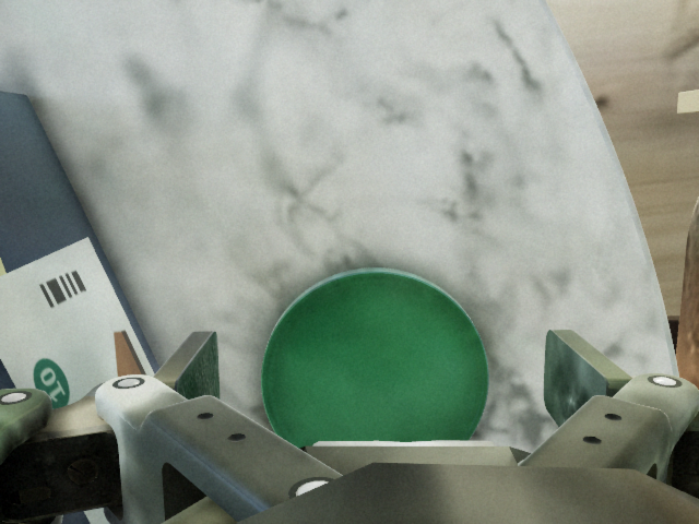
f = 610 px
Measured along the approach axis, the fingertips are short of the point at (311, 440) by 5.6 cm.
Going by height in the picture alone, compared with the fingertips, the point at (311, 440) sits lower.
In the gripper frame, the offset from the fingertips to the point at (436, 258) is 2.4 cm to the right, 1.6 cm up and 6.3 cm forward.
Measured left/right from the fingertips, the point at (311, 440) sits 2.4 cm to the left.
